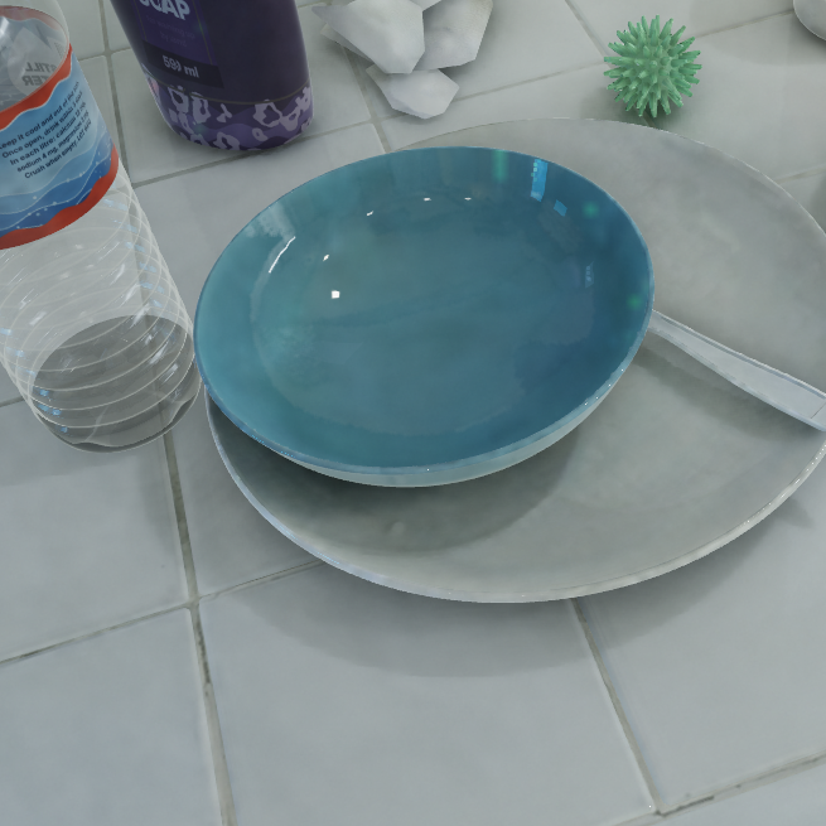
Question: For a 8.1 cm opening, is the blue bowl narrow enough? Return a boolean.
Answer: false

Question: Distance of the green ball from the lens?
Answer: 48.4 cm

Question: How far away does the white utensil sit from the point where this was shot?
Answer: 38.0 cm

